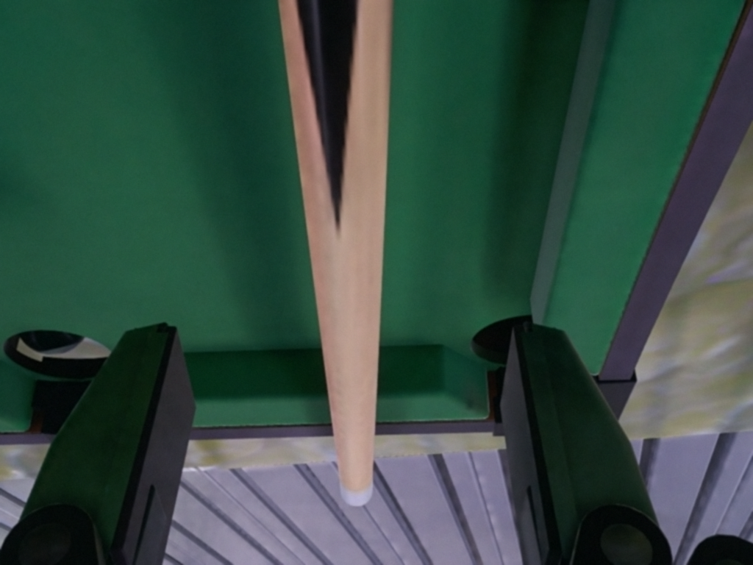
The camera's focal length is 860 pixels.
**Question:** In 3D, how far are the fingertips from the wooden cue stick @ (x=340, y=207) in cm? No need to be exact. Just the number.
**Answer:** 3

**Question:** how far do the fingers have to go forward to get to the point at (x=115, y=27)
[cm] No need to be exact. Just the number.
**Answer:** 6

**Question:** Estimate how much forward motion is left before the fingertips draw level with the point at (x=659, y=134). [cm] No need to be exact. Just the number.
**Answer:** 4

**Question:** Can you confirm the jaws are lined up with the point at (x=123, y=79) to within 2 cm? (yes/no)
**Answer:** no

**Question:** Project the fingertip-to-point at (x=123, y=79) vector onto the approach axis: how long is it in cm? No need to be exact. Just the number.
**Answer:** 6

**Question:** I need to line up with the point at (x=659, y=134). How far sideways in cm? No need to be exact. Just the number. Count right as positive.
**Answer:** +6

